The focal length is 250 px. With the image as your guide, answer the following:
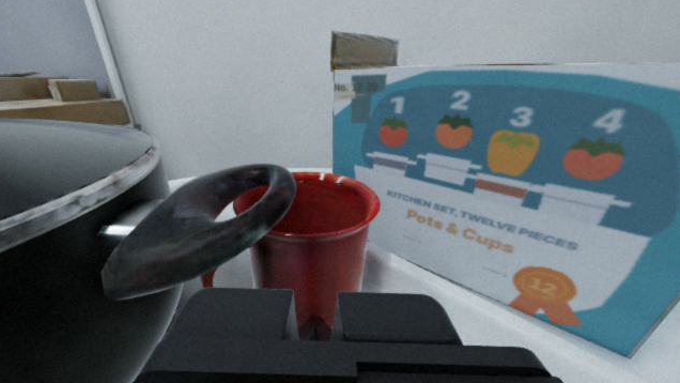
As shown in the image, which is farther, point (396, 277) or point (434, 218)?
point (434, 218)

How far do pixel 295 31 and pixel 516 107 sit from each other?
22.65 inches

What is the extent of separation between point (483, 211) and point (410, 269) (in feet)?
0.218

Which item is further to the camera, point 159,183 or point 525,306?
point 525,306

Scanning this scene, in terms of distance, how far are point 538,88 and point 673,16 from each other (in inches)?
21.00

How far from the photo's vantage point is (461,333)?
0.536ft

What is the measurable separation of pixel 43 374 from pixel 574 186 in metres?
0.254

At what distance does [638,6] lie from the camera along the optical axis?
1.489ft

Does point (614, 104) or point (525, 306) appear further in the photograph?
point (525, 306)

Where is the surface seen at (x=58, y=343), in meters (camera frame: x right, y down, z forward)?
(-0.096, 0.052, 0.074)

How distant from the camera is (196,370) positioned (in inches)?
1.22

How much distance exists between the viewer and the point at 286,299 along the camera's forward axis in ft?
0.148

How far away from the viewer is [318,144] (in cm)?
68.3

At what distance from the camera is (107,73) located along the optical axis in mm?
756

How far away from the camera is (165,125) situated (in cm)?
80.4

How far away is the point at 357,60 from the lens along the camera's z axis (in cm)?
25.1

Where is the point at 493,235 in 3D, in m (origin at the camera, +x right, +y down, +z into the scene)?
(0.108, 0.033, 0.191)
